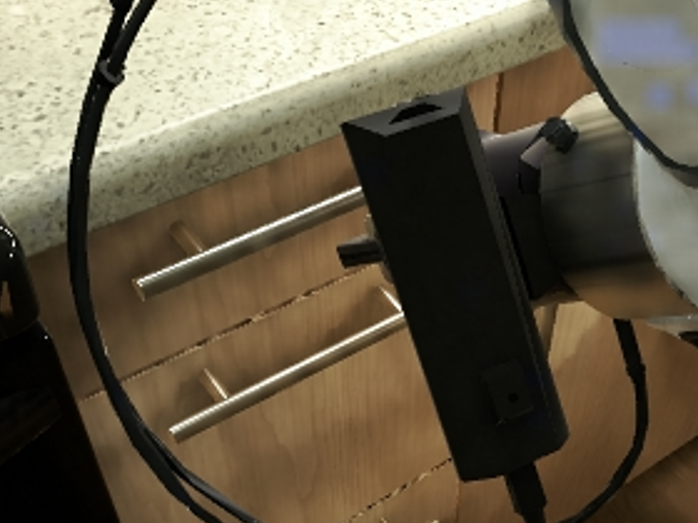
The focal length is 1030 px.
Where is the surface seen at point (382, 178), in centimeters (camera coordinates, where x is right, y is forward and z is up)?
(1.2, 34.2, 2.7)

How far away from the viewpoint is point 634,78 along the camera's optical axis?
27.5cm

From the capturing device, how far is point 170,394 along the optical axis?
0.65 m

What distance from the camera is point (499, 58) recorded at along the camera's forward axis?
57.2 centimetres

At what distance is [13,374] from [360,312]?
0.34m

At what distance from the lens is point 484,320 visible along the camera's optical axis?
1.143ft

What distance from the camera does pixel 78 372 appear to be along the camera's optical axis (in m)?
0.59

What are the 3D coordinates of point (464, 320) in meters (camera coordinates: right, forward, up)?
(0.039, 0.347, -0.020)

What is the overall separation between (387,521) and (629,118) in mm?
676

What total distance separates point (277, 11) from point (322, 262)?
0.16m

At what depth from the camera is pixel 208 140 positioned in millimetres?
497

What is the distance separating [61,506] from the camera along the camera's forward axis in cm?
45.2

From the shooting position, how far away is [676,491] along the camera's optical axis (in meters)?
1.33

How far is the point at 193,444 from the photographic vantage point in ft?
2.26

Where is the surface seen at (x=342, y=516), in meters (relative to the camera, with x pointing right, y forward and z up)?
(-0.005, 0.864, -0.215)

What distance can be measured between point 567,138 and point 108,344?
0.33 metres
